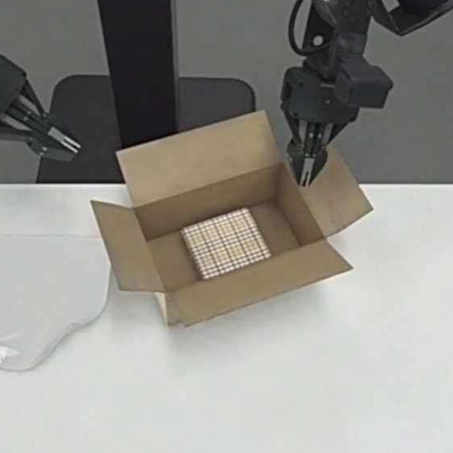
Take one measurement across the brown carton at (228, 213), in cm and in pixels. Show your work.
Real span ≈ 33.1 cm
Edge pixels: (108, 254), (351, 173)
Span in pixels = √((351 - 108)² + (254 - 173)²) = 256 px
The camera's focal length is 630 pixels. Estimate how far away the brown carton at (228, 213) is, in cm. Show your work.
Distance = focal length × real span / span in pixels = 630 × 33.1 / 256 = 81.5 cm
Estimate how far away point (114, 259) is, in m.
0.732
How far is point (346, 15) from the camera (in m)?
0.638
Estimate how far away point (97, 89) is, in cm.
178.6
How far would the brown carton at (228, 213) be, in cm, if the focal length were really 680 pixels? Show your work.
Distance = focal length × real span / span in pixels = 680 × 33.1 / 256 = 87.9 cm
